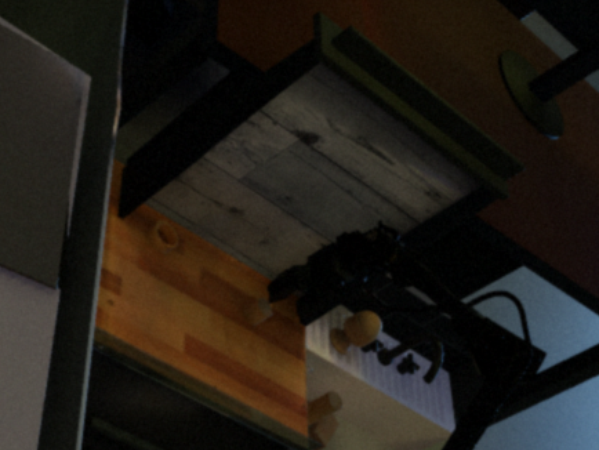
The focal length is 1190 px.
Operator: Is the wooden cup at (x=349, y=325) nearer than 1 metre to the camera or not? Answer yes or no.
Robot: No
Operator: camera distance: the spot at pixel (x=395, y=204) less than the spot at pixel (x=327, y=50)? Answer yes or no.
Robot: No
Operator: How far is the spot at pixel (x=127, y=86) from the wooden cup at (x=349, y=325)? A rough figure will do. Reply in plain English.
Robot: I'd say 0.5 metres.
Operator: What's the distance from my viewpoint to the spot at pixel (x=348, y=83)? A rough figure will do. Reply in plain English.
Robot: 1.4 metres or so.
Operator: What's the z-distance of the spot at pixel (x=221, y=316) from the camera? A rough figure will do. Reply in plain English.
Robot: That's 1.6 metres.
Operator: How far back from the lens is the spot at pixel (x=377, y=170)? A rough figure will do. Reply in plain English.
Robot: I'd say 1.5 metres.
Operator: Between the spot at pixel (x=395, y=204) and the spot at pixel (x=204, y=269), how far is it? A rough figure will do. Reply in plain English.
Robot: The distance is about 0.3 metres.
